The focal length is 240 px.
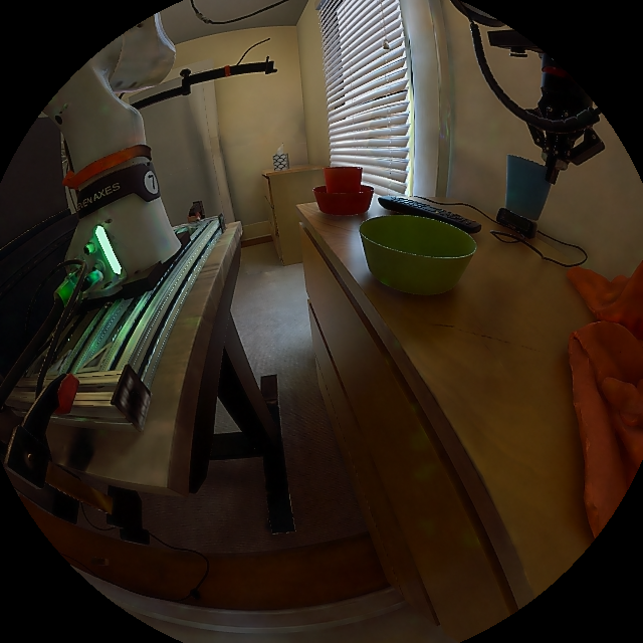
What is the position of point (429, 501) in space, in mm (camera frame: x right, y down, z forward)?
(94, 157, 154)

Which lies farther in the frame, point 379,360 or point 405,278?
point 379,360

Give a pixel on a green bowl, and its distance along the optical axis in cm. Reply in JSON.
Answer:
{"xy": [435, 264], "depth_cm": 17.2}

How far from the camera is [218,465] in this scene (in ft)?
2.477

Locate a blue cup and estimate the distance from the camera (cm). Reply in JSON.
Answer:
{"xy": [529, 192], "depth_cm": 20.0}

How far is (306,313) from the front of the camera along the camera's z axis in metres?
1.425

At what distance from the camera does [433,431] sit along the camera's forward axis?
15.6 cm

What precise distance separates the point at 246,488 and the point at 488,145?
1.305m

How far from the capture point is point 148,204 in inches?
8.93

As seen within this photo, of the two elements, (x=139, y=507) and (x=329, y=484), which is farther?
(x=329, y=484)

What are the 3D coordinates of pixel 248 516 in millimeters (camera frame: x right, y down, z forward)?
(-249, 668, 608)

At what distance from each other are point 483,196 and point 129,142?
766 mm

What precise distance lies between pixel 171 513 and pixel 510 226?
1354mm

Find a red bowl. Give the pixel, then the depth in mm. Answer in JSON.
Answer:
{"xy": [335, 200], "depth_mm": 382}

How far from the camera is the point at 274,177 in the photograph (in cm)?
146.4

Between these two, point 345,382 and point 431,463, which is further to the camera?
point 345,382

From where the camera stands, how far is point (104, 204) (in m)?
0.178

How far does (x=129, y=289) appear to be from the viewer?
23.0 cm

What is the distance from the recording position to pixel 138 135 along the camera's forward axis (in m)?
0.174

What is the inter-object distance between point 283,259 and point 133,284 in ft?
5.628
